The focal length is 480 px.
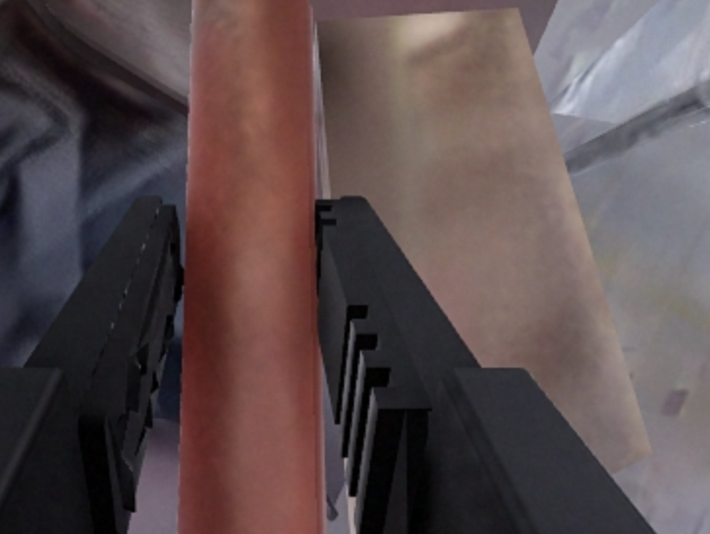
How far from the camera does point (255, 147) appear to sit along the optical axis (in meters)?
0.06

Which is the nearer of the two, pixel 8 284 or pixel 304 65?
pixel 304 65

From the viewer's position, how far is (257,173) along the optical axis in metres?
0.06

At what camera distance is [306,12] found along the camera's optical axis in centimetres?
6.8

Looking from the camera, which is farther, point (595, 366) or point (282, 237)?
point (595, 366)

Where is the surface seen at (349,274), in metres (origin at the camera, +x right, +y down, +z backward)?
(-0.001, 0.000, -0.052)

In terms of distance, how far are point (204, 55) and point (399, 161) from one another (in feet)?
0.13

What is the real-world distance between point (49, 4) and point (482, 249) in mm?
197

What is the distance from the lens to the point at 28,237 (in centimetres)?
14.4

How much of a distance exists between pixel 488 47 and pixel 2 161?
0.505 ft

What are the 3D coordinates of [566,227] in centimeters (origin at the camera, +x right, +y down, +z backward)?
(3.3, -0.8, -8.8)

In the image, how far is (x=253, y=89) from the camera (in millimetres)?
61

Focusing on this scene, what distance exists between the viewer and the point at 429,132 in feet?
0.28

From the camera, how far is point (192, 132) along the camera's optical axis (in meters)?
0.06

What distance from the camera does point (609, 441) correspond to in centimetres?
8.7

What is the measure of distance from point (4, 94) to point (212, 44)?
13.3 cm

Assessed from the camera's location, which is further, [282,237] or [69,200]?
[69,200]

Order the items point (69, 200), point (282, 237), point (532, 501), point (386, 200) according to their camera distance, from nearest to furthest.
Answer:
point (532, 501), point (282, 237), point (386, 200), point (69, 200)

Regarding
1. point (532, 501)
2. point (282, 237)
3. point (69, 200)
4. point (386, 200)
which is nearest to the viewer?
point (532, 501)

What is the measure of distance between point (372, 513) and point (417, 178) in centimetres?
5.5

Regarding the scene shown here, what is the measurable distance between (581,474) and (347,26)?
79 millimetres

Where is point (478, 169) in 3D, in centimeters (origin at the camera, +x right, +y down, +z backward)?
(2.0, -1.8, -8.7)

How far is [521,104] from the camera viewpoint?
8.9cm
